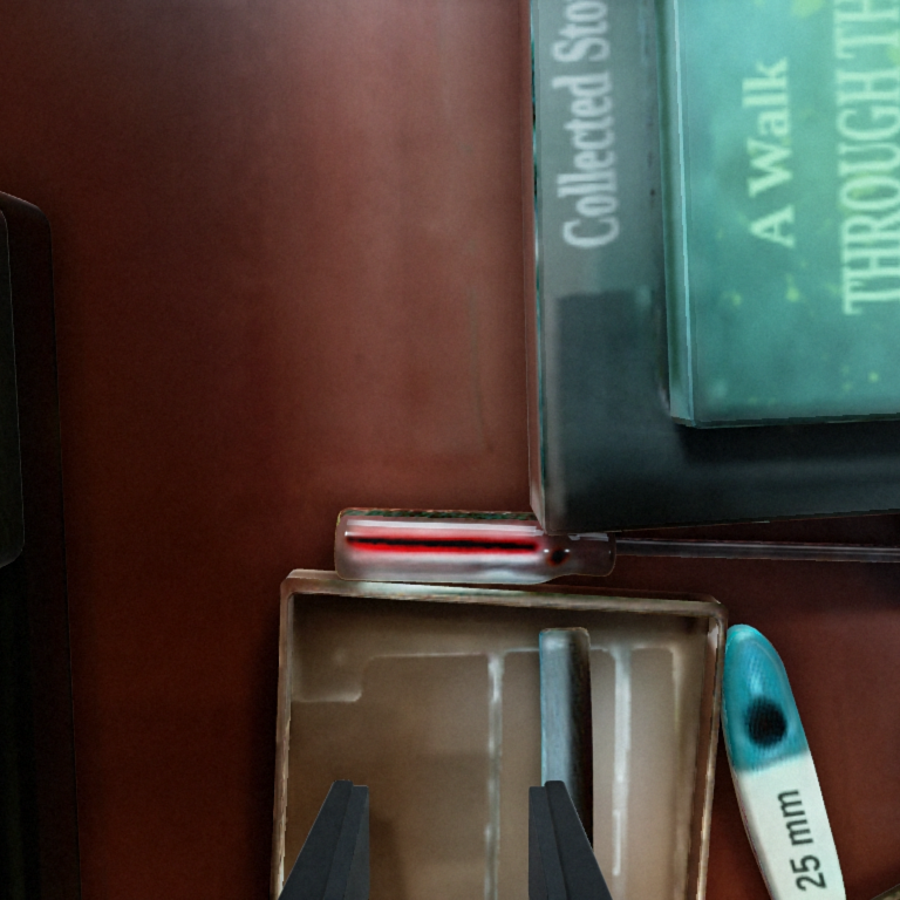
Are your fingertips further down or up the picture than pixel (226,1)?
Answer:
The fingertips are further down in the picture.
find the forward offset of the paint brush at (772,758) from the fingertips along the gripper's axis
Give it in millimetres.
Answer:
About 12 millimetres along the axis.
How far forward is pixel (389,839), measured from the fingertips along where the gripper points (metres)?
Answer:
0.016 metres in the pointing direction.
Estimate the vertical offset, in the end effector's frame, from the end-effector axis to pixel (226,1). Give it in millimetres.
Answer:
You'd move 168 millimetres up.
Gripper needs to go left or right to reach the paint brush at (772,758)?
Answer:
Looks like right.
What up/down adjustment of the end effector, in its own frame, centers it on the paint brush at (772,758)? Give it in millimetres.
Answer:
It's 12 millimetres up.
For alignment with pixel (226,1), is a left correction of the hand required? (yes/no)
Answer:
Yes.
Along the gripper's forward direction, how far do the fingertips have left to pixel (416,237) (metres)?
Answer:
Looks like 0.018 metres.
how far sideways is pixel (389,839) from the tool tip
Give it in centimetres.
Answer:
Looks like 1.3 centimetres left.
